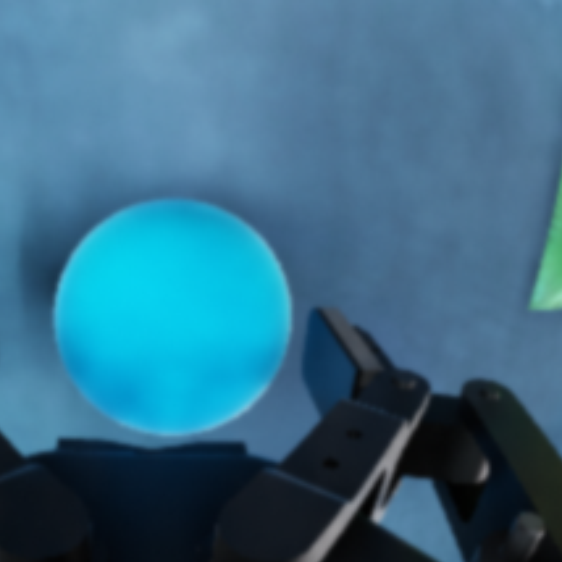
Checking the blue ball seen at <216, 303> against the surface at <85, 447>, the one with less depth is the surface at <85, 447>.
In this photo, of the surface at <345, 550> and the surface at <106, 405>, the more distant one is the surface at <106, 405>.
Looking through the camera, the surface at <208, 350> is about 12 centimeters away.
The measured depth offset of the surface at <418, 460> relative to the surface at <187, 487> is 3 centimeters.
